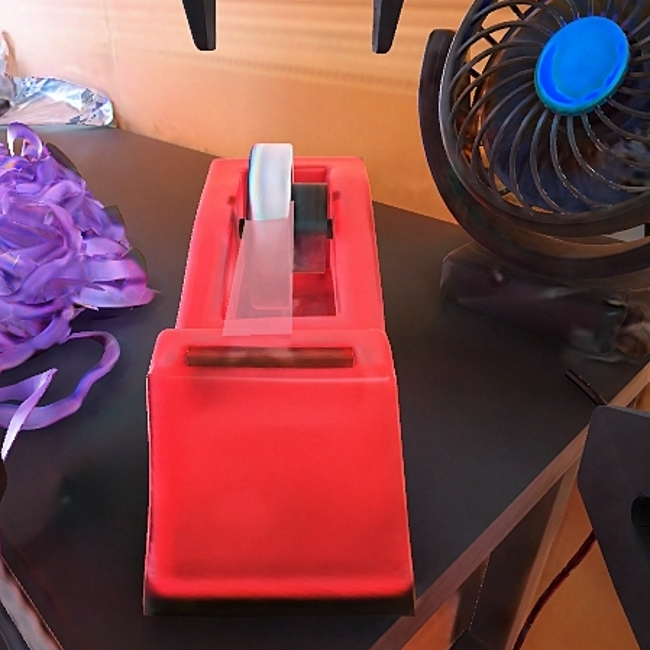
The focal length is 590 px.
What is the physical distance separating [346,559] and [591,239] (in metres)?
0.225

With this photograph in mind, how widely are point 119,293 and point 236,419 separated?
0.167 metres

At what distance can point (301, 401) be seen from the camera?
105 millimetres

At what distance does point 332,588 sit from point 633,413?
7.7cm

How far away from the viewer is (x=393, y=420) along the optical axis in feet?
0.353

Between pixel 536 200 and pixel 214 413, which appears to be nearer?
pixel 214 413

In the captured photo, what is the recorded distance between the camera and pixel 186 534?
0.120m

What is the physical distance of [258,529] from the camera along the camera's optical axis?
4.68 inches

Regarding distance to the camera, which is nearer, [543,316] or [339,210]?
[339,210]

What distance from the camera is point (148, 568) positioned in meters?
0.123

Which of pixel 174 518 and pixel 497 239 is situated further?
pixel 497 239

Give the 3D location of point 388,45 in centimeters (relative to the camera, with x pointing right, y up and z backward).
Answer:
(1.6, 7.0, -15.5)

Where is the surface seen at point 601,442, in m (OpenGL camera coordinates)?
(0.040, -0.017, -0.085)

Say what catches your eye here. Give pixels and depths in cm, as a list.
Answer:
- black desk fan (578, 64): 20.7 cm

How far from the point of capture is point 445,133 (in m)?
0.239

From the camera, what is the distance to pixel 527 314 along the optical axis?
0.249 metres

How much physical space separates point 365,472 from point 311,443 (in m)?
0.012

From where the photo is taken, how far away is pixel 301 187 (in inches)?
7.00
